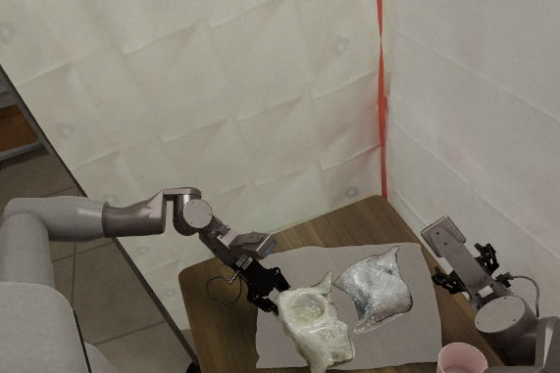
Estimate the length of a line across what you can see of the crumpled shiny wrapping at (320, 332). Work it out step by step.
Physical span ≈ 17.0 cm
Opposite edges: (300, 287), (335, 366)
Span in the image = √((335 − 300)² + (366 − 287)²) = 86 px
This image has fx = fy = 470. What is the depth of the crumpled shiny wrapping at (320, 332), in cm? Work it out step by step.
Distance from the camera = focal length × physical span / span in the image = 470 × 17.0 / 86 = 92.9 cm
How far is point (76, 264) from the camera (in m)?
2.451
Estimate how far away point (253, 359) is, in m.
1.037
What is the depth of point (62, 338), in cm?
39.4
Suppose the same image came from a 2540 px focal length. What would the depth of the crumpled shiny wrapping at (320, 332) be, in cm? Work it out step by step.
Distance from the camera = focal length × physical span / span in the image = 2540 × 17.0 / 86 = 502.1 cm
